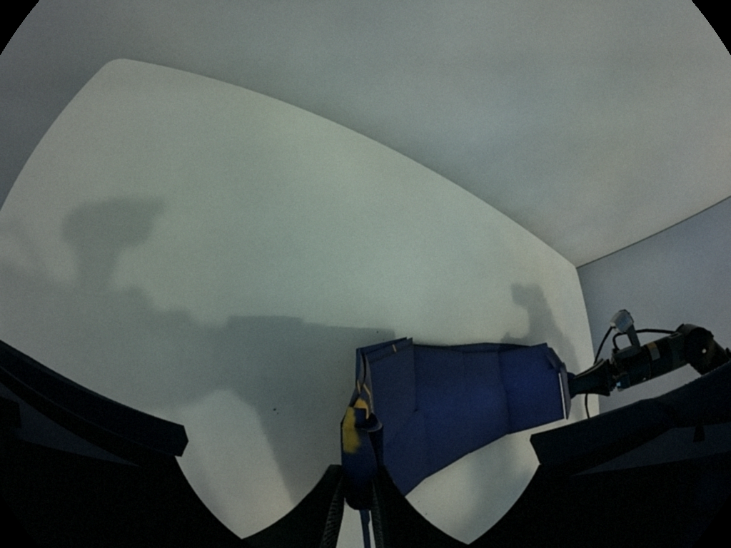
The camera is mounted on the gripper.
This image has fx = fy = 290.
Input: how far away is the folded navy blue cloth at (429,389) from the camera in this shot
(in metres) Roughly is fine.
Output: 0.27 m
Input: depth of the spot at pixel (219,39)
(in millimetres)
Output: 231 mm
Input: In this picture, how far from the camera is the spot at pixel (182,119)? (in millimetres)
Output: 233 mm
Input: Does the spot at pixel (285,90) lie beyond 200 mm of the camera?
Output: yes
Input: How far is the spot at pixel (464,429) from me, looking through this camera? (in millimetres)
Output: 287 mm
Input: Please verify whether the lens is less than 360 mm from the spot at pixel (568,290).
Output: no
